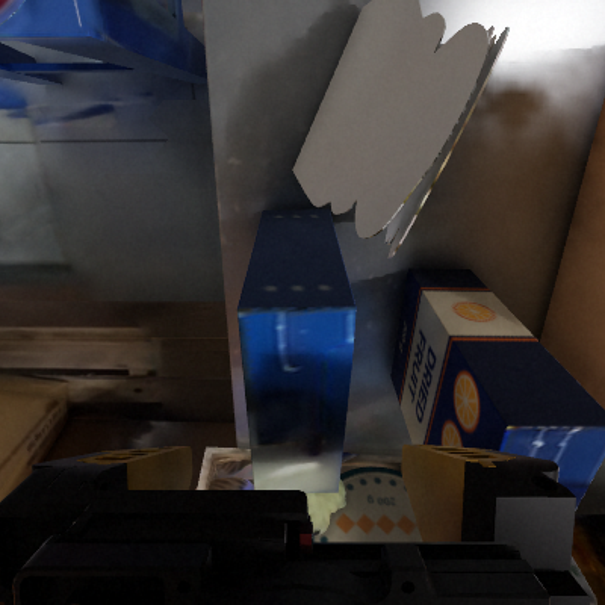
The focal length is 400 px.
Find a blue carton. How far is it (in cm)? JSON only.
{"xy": [294, 336], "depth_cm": 17.1}
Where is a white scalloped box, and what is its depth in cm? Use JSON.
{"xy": [413, 79], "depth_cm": 16.9}
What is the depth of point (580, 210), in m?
0.287
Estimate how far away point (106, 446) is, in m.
0.602
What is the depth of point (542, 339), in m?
0.341
